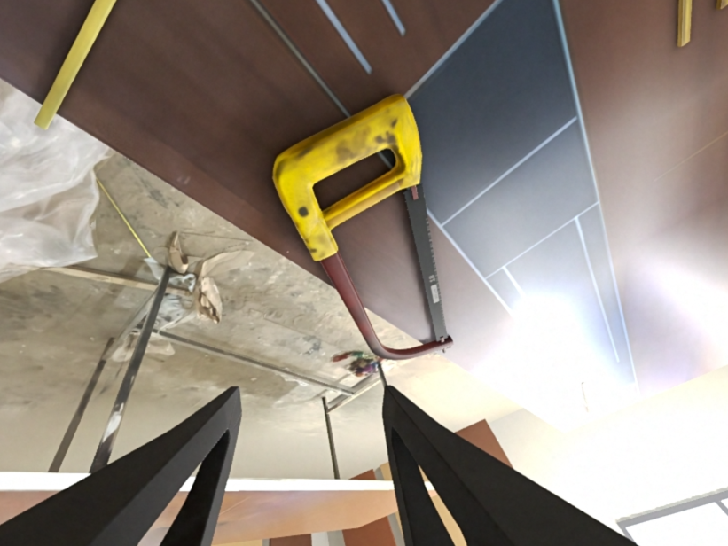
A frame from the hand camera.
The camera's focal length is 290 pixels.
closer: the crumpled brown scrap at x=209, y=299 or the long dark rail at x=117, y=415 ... The long dark rail
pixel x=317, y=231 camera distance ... 30 cm
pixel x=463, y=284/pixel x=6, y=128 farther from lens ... Pixel x=6, y=128
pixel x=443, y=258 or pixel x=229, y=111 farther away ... Pixel x=443, y=258
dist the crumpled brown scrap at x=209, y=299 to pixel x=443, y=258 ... 128 cm
